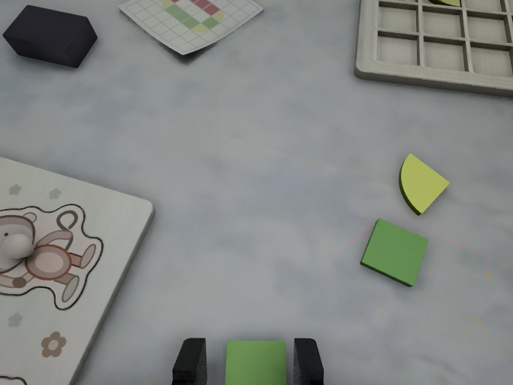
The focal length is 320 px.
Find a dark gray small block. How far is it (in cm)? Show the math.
Location: (35, 42)
Edges: (44, 61), (55, 10)
Apparent size = √((55 − 44)² + (61 − 10)²) = 52 px
Actual size ≈ 3.3 cm
Depth = focal length × actual size / apparent size = 320 × 3.3 / 52 = 20.3 cm
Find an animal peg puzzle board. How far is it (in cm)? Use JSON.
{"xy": [53, 359], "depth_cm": 13.6}
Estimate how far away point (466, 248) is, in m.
0.160
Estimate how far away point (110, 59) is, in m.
0.209
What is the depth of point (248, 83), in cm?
20.1
